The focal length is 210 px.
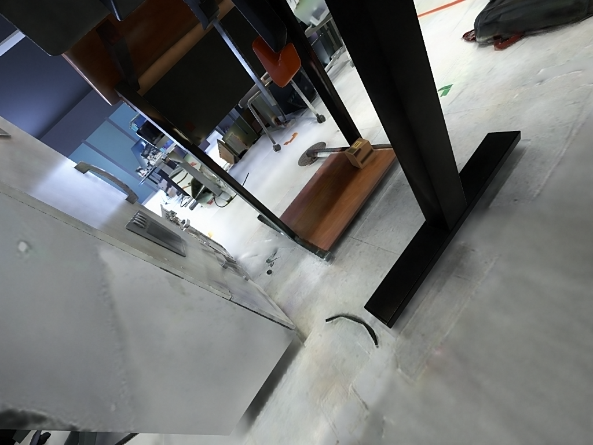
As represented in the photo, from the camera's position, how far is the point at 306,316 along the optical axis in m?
0.662

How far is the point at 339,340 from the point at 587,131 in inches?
30.02

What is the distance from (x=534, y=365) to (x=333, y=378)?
369 mm

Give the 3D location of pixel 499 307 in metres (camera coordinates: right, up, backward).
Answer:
(0.388, -0.163, -0.406)

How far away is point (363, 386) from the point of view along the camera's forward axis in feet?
1.525

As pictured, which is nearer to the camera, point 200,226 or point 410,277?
point 410,277

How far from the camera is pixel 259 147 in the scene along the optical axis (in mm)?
2297

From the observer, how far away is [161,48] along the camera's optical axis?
1.768 ft

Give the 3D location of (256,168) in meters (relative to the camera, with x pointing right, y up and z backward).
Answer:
(-0.365, 0.491, -1.922)

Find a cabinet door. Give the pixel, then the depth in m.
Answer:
(105,211), 0.375 m

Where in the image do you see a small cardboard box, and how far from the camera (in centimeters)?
(359,153), 82.4 centimeters

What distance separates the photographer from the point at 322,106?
1.791 m

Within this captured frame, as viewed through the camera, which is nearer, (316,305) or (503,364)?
(503,364)

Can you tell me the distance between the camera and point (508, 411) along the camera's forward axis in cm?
33.1

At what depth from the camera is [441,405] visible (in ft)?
1.238

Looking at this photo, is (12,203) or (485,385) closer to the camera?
(12,203)

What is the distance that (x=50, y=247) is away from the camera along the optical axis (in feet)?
0.944

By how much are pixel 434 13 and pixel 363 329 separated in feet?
7.014

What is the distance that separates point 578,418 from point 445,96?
100.6cm

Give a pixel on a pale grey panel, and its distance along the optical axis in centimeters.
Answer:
(257, 296), 59.4 centimeters
